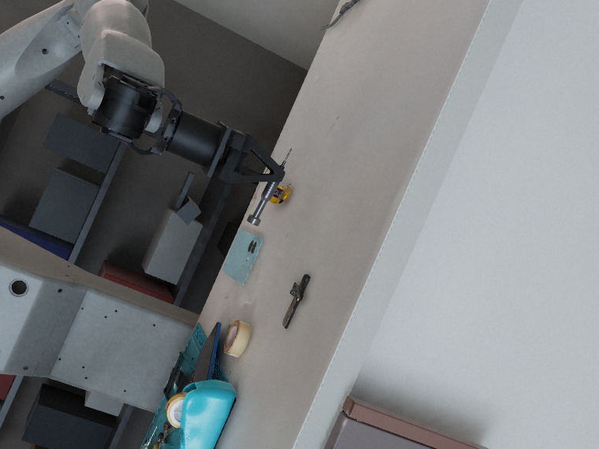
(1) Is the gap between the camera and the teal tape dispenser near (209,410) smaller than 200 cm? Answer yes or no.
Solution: yes
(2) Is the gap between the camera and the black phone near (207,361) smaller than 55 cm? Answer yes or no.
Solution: no
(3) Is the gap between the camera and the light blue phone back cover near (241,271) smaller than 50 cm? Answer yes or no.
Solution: no
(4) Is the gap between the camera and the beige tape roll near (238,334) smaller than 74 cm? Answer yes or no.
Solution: no
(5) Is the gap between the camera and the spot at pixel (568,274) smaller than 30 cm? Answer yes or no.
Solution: no
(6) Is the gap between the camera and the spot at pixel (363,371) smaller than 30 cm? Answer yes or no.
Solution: no
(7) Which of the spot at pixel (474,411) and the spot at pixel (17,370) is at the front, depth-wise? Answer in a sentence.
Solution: From the camera's viewpoint, the closer of the spot at pixel (474,411) and the spot at pixel (17,370) is the spot at pixel (474,411).
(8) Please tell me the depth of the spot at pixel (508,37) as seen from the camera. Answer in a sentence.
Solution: By my estimate, the spot at pixel (508,37) is 70.2 cm from the camera.
